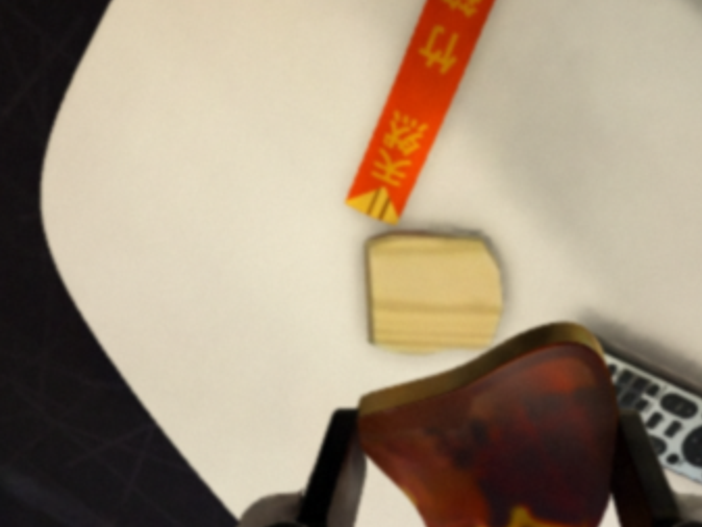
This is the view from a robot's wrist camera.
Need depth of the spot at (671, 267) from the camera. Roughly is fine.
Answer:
11 in
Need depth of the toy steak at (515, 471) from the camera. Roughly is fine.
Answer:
6 in
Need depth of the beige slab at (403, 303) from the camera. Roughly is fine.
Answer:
12 in
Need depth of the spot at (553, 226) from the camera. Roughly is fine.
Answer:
11 in
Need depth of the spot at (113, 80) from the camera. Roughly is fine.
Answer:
11 in
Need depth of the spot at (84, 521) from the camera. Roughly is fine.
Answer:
60 in
